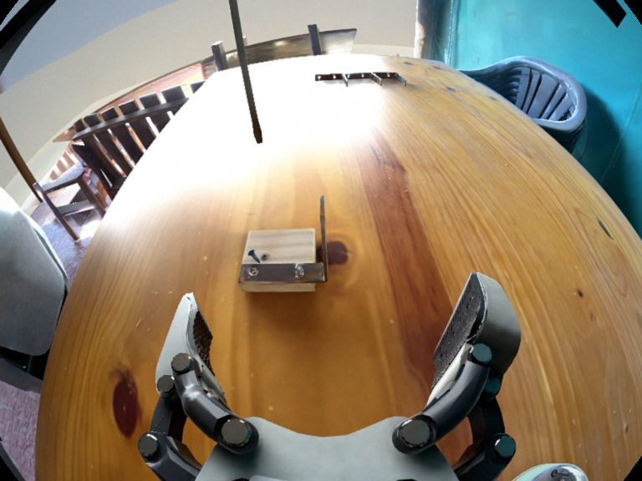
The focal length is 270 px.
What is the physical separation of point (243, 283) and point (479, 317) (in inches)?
5.73

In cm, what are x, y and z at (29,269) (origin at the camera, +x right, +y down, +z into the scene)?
(-36.4, 3.6, 18.7)

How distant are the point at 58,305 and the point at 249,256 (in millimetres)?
339

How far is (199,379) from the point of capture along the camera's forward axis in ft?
0.233

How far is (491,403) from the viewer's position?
6.7 centimetres

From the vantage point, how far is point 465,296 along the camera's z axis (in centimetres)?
9.3

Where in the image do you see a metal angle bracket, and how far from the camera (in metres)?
(277, 270), 0.178 metres

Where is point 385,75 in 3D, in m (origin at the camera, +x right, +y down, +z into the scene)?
(0.142, -0.361, 0.493)

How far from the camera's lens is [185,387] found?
0.064 metres

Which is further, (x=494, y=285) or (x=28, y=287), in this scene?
(x=28, y=287)

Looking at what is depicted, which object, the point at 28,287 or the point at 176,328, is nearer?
the point at 176,328

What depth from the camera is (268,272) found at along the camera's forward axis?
0.178 meters

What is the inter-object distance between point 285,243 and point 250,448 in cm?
15.4

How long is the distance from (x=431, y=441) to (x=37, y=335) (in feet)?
1.395

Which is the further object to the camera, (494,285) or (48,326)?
(48,326)

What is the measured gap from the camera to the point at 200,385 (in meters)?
0.067

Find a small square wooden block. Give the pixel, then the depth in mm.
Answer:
(272,250), 192 mm

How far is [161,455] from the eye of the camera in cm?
5.2

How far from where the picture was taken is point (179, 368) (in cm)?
7.0
